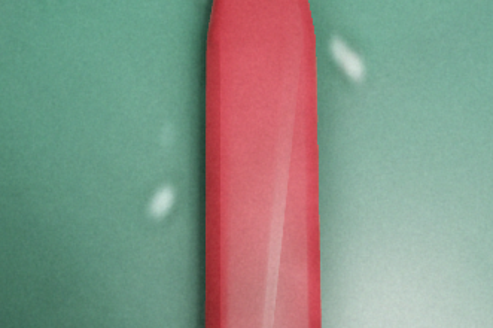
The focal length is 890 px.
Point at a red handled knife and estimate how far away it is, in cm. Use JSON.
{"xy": [276, 291], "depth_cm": 13.0}
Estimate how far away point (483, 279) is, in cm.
13.9
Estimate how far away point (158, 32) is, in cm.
14.9
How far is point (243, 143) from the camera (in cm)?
13.5
